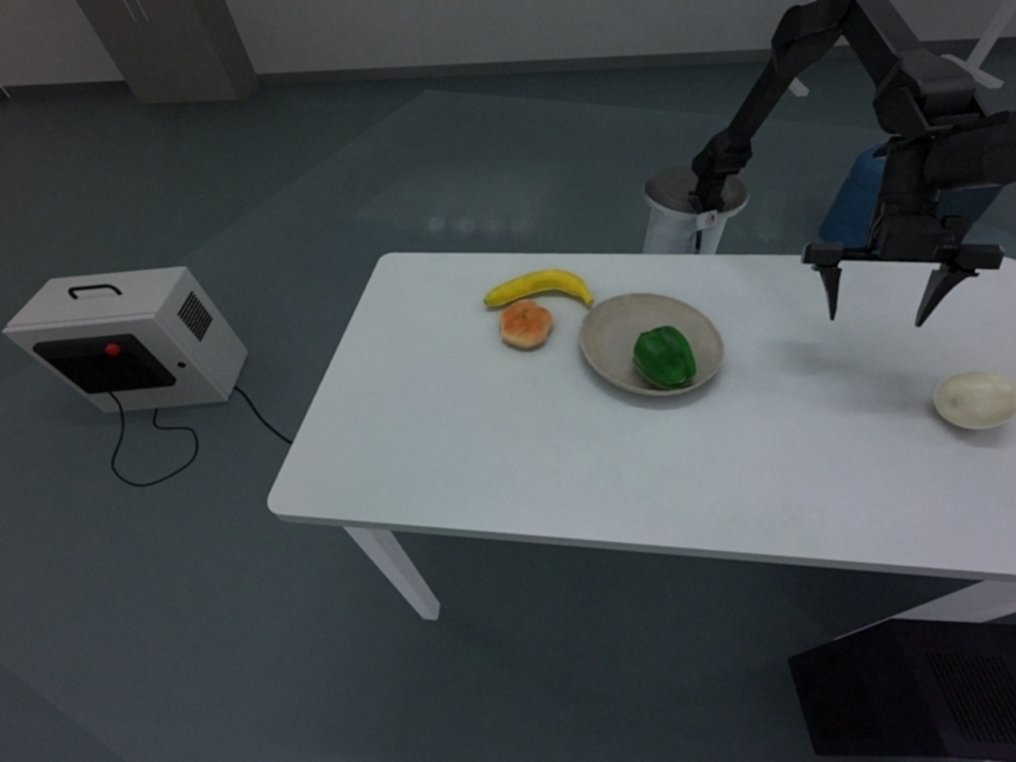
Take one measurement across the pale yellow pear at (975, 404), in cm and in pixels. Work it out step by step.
True size ≈ 7.5 cm
Endpoints: (975, 369), (975, 428)
Size in pixels = 428 - 369 = 59 px
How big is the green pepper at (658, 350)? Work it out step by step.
True size ≈ 9.9 cm
Endpoints: (641, 333), (690, 382)
Size in pixels = √((690 - 641)² + (382 - 333)²) = 69 px
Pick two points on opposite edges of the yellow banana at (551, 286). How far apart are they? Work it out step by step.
True size ≈ 16.2 cm
Endpoints: (494, 287), (586, 286)
Size in pixels = √((586 - 494)² + (287 - 286)²) = 92 px
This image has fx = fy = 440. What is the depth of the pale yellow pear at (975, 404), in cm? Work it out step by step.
Distance = focal length · true size / size in pixels = 440 · 7.5 / 59 = 55.9 cm
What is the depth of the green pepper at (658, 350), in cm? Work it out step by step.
Distance = focal length · true size / size in pixels = 440 · 9.9 / 69 = 63.1 cm
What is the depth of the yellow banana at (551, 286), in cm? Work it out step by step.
Distance = focal length · true size / size in pixels = 440 · 16.2 / 92 = 77.5 cm
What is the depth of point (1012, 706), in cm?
66.1
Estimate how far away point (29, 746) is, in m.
1.04
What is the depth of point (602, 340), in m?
0.73
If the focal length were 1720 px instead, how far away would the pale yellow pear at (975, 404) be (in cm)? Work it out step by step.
Distance = focal length · true size / size in pixels = 1720 · 7.5 / 59 = 218.6 cm
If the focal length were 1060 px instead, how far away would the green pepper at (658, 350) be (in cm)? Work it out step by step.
Distance = focal length · true size / size in pixels = 1060 · 9.9 / 69 = 152.1 cm
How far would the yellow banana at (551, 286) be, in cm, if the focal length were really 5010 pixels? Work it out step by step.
Distance = focal length · true size / size in pixels = 5010 · 16.2 / 92 = 882.2 cm
